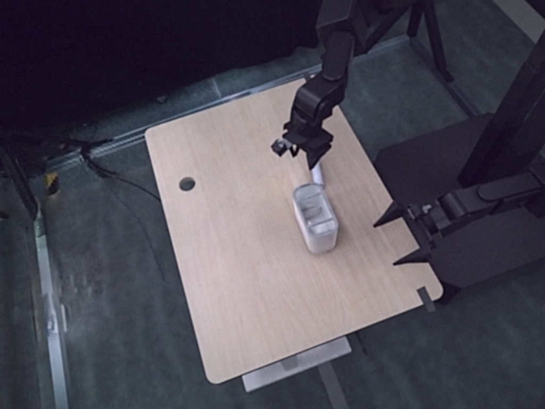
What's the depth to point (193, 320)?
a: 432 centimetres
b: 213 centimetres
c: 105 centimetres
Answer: c
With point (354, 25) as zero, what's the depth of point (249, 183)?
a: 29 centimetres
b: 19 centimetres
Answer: a
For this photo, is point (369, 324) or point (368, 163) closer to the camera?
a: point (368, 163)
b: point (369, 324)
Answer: b
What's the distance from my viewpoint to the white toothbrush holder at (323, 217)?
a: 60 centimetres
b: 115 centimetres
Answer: b
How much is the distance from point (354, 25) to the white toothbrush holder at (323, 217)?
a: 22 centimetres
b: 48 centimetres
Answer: b
